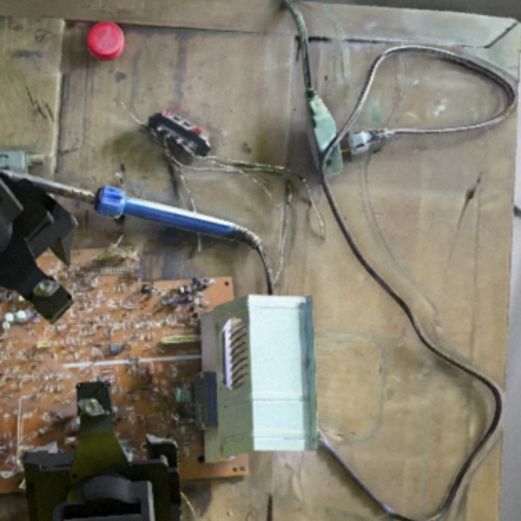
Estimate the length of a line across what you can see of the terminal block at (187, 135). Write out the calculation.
Physical size ≈ 5.7 cm
Edge pixels: (152, 116), (211, 149)
Size in pixels = √((211 − 152)² + (149 − 116)²) = 68 px
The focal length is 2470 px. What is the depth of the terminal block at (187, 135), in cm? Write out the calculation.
Depth = focal length × physical size ÷ size in pixels = 2470 × 5.7 ÷ 68 = 207.0 cm
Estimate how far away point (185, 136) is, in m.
2.065
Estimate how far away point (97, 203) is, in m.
2.040
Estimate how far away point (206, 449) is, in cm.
204.0
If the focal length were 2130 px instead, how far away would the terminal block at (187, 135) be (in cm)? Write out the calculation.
Depth = focal length × physical size ÷ size in pixels = 2130 × 5.7 ÷ 68 = 178.5 cm
